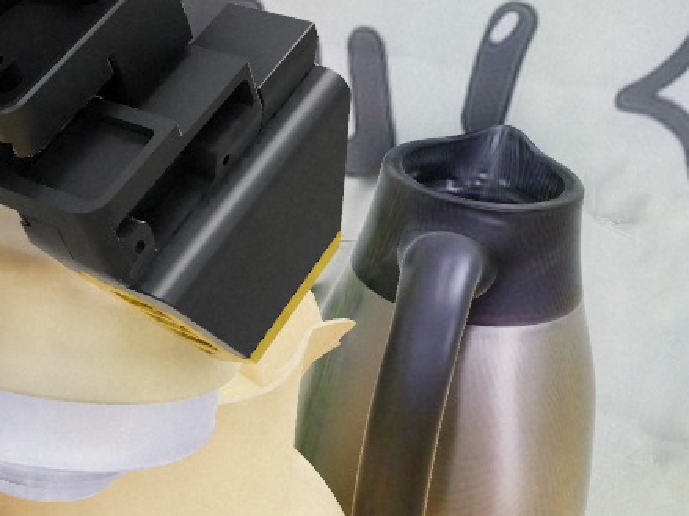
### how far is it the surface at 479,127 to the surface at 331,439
15.4 centimeters

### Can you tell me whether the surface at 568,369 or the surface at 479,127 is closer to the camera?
The surface at 568,369

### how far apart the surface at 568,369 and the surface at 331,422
9.1 centimeters

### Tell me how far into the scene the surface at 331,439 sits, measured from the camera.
44.1 centimeters

